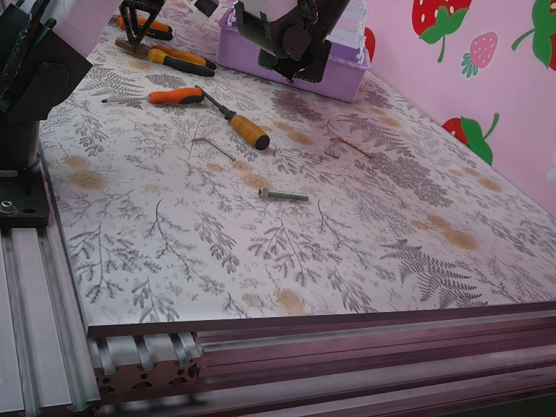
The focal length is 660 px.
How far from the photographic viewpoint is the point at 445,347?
27.32 inches

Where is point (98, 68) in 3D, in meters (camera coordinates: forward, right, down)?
(0.981, -0.266, -0.207)

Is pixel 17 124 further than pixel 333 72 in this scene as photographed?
No

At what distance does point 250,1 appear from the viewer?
799mm

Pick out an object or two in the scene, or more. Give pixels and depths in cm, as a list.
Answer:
- screwdriver (245, 132): 88.3 cm

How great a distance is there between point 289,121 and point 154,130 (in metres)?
0.237

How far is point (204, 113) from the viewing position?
0.944m

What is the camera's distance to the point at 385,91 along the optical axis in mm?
1277

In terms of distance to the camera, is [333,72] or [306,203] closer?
[306,203]

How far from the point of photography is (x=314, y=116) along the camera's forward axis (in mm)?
1054

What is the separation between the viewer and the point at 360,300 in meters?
0.648

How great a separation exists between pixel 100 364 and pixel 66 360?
2.6cm

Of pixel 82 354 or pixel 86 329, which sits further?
pixel 86 329

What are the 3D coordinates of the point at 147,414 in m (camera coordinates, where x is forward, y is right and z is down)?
(0.512, -0.101, 0.159)

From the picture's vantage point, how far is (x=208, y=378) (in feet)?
1.845

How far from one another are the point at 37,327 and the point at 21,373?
0.133ft

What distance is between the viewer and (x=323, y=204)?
801 mm

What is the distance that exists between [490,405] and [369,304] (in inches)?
6.68
